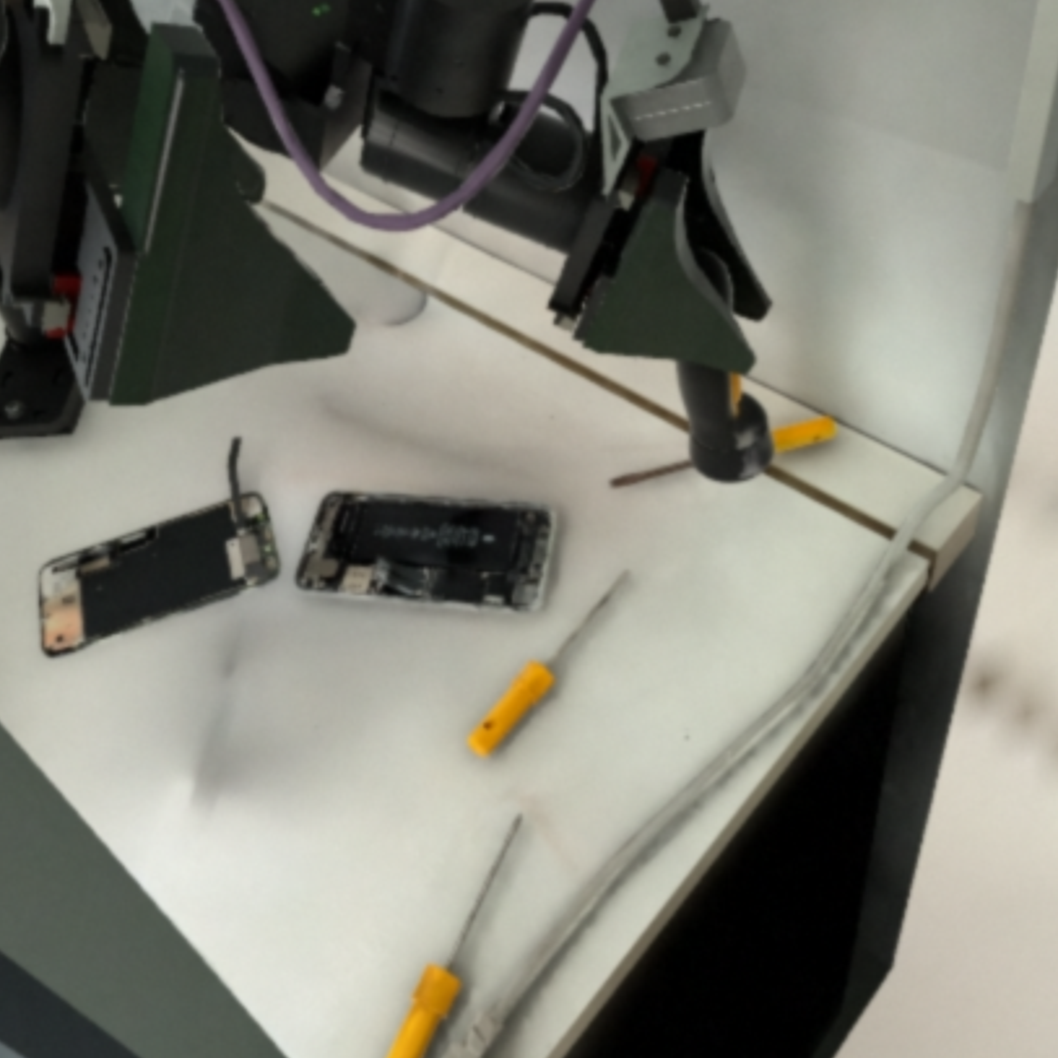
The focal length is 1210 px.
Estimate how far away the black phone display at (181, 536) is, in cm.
74.2
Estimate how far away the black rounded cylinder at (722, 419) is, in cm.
65.2
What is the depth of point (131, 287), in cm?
30.5
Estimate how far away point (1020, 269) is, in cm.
54.1
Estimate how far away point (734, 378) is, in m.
0.612
